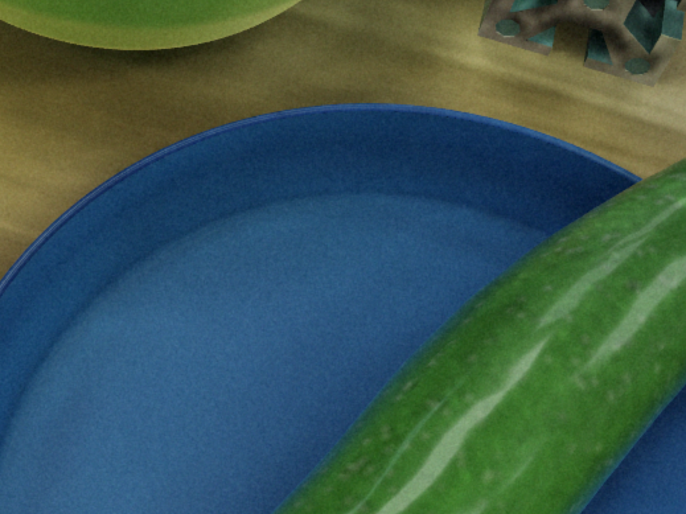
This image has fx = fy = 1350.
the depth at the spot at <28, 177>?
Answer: 289 mm.
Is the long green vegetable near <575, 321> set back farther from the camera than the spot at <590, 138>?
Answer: No.
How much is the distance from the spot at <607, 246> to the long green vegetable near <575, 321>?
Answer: 19 mm.
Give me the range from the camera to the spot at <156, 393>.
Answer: 266 mm.
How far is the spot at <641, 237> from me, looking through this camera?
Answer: 248 mm.
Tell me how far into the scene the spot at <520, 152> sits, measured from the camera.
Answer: 294 mm.
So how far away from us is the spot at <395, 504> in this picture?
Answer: 217 mm.
